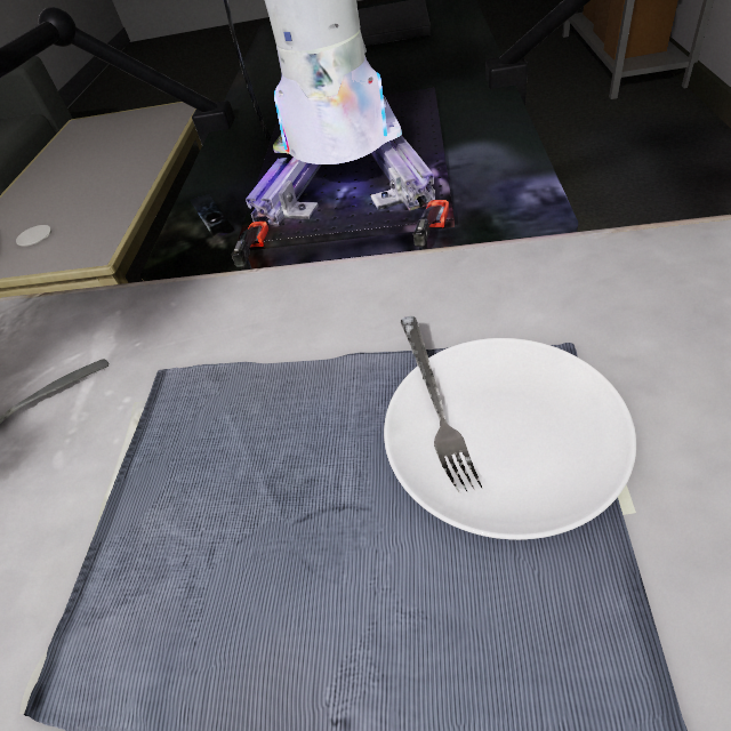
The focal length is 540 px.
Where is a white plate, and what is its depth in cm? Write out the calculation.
Position in the image: (563, 466)
Endpoints: (385, 438), (636, 438)
Size in the image = 636 - 385 = 251 px
Actual size ≈ 19.5 cm
Depth = focal length * actual size / size in the image = 540 * 19.5 / 251 = 42.0 cm
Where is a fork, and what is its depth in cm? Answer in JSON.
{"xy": [447, 439], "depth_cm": 45.4}
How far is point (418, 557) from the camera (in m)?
0.403
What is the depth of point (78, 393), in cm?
58.6
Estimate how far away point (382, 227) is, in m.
0.737
